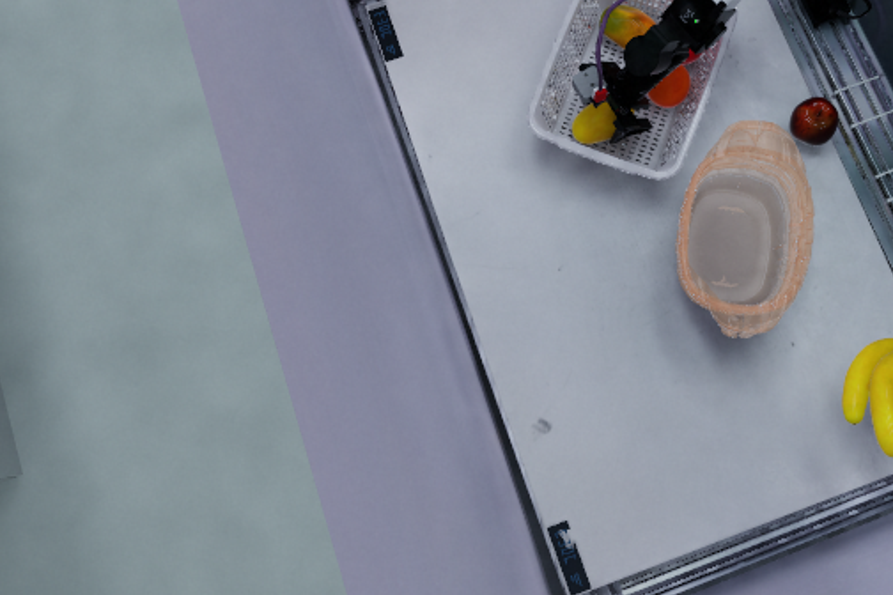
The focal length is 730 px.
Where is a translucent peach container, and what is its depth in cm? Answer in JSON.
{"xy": [750, 218], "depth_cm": 126.8}
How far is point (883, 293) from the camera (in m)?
1.24
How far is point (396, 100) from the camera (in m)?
1.35
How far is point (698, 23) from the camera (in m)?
1.06
